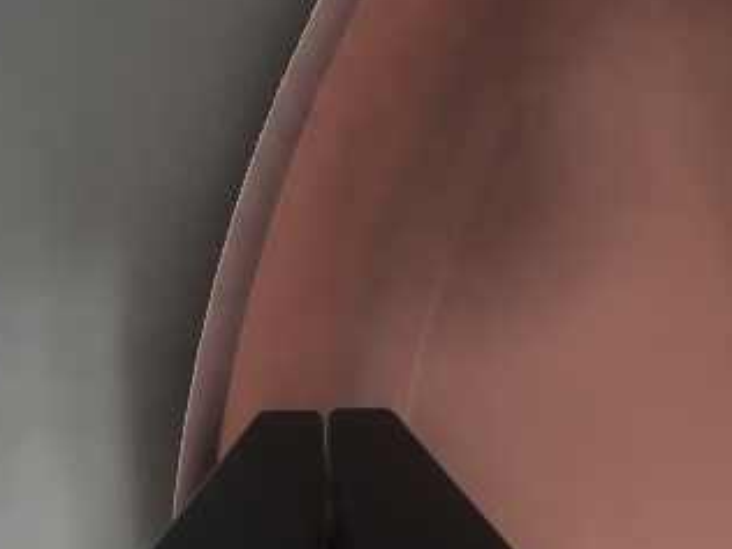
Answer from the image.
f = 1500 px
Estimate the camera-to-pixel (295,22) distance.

The depth is 12.5 cm.

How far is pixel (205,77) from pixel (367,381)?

I get 2.8 cm.

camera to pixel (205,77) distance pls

It's roughly 12.3 cm from the lens.

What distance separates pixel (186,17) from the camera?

Close to 12.3 cm.

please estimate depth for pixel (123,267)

Somewhere near 12.3 cm.

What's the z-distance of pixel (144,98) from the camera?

12.2 cm or so.

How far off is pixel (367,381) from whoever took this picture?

It's about 12.0 cm away.

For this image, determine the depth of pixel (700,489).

Looks like 12.9 cm.

